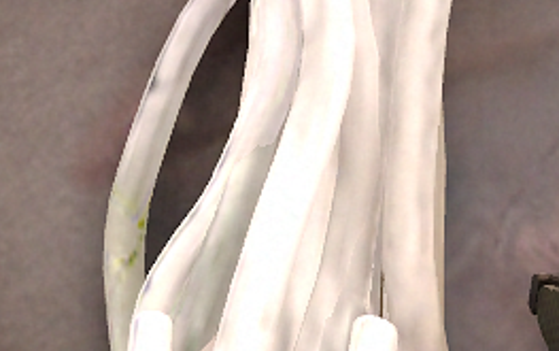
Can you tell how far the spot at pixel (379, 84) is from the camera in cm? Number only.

10.6

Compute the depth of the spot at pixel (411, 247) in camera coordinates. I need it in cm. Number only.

9.6

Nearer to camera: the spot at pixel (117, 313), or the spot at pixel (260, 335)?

spot at pixel (260, 335)

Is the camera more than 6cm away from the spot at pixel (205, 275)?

Yes

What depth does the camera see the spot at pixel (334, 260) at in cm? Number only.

9.8

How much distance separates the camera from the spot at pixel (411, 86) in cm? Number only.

10.4

